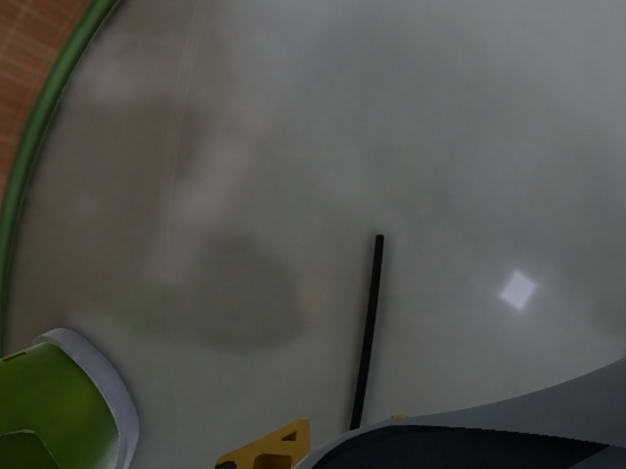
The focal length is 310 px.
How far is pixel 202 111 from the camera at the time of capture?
0.516 feet

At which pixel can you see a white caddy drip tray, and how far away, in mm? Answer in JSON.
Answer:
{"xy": [104, 383], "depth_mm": 168}

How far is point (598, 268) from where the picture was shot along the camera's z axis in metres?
0.149

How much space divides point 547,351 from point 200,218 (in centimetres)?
23.4

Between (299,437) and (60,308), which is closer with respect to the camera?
(299,437)

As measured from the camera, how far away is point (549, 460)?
0.033 ft

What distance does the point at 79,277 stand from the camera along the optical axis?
17.9 cm

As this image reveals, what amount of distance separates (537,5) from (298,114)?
7.12 inches

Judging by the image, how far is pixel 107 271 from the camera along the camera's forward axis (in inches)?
6.92

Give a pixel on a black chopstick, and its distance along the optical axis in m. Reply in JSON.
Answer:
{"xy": [370, 315], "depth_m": 0.159}

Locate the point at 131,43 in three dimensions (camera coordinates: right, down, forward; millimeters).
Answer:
(-122, -121, 155)

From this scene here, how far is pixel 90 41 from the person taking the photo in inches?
6.03

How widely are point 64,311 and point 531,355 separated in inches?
13.07

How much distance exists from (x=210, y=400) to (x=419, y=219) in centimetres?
17.2

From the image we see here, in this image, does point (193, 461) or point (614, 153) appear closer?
point (614, 153)

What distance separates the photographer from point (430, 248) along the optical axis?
157 millimetres

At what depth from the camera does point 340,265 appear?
16.2 cm

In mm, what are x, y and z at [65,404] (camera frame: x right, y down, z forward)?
(-154, 110, 135)

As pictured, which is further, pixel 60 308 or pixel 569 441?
pixel 60 308
